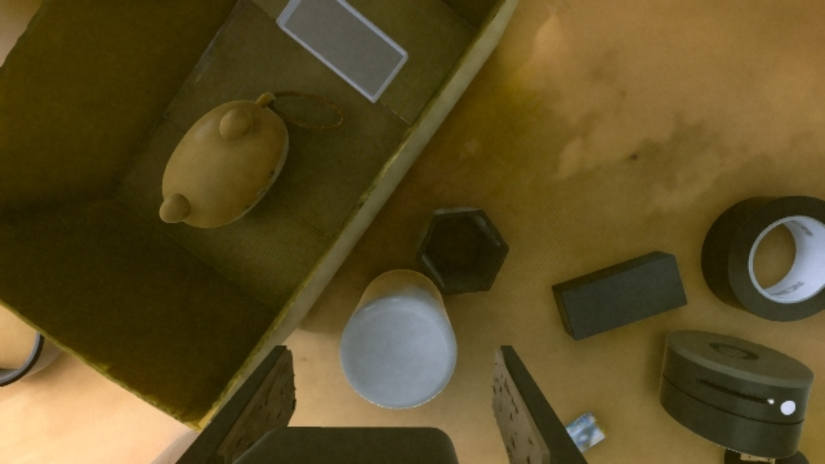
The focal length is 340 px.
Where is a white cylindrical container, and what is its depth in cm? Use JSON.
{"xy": [393, 366], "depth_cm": 14.7}
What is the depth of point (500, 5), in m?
0.117
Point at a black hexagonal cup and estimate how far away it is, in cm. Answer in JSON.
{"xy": [454, 258], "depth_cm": 19.3}
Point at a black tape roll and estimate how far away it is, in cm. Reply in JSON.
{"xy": [743, 293], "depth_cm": 18.5}
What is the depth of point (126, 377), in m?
0.131
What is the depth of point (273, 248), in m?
0.197
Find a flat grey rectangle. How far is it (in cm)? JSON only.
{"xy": [365, 59], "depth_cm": 17.8}
